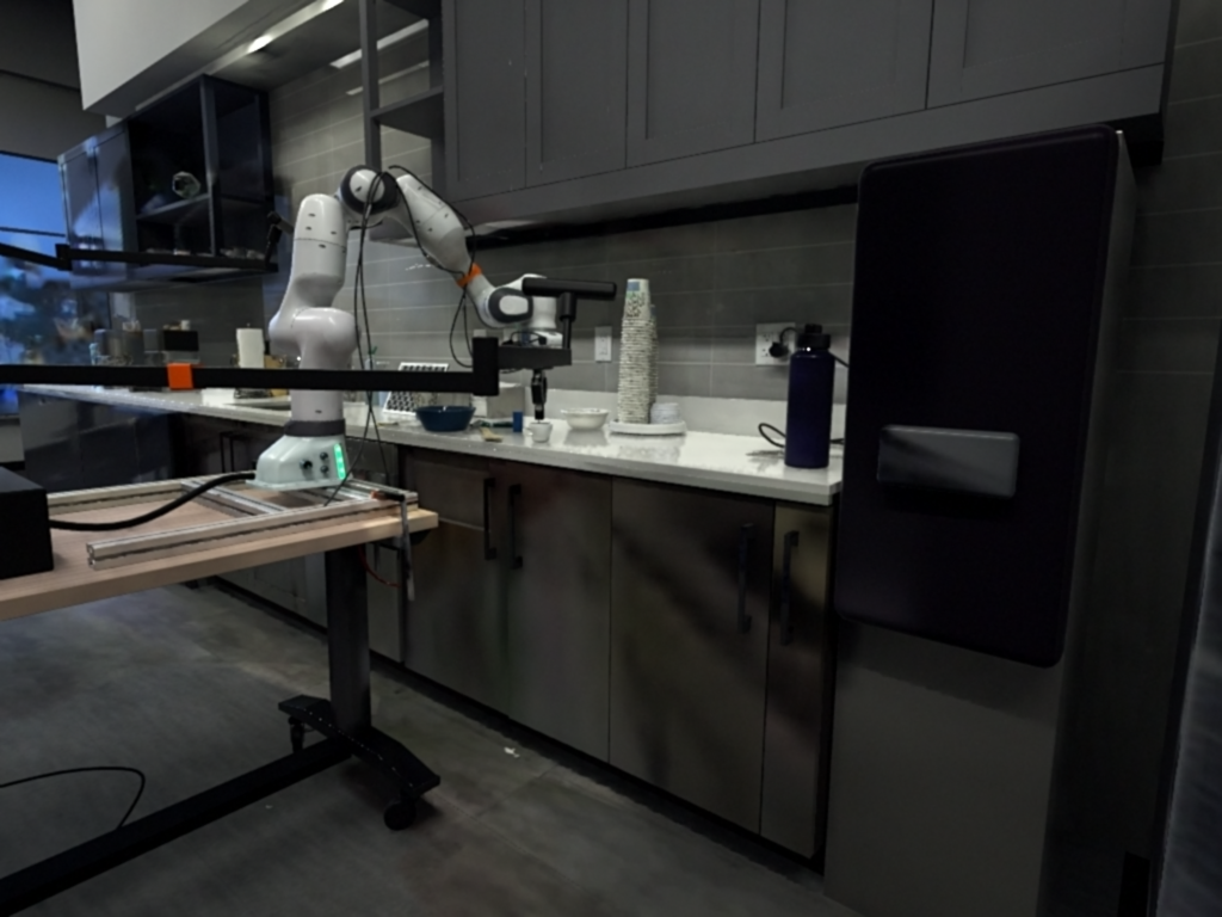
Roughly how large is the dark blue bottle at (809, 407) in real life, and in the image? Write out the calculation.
Actual size ≈ 24.1 cm
Edges: (806, 469), (813, 348)
Apparent size = √((813 − 806)² + (469 − 348)²) = 121 px
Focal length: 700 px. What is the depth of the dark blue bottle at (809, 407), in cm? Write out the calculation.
Depth = focal length × actual size ÷ apparent size = 700 × 24.1 ÷ 121 = 139.4 cm
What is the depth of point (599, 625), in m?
1.653
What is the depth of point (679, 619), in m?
1.504
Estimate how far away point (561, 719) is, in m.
1.766
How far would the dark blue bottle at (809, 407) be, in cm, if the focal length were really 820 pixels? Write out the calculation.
Depth = focal length × actual size ÷ apparent size = 820 × 24.1 ÷ 121 = 163.3 cm
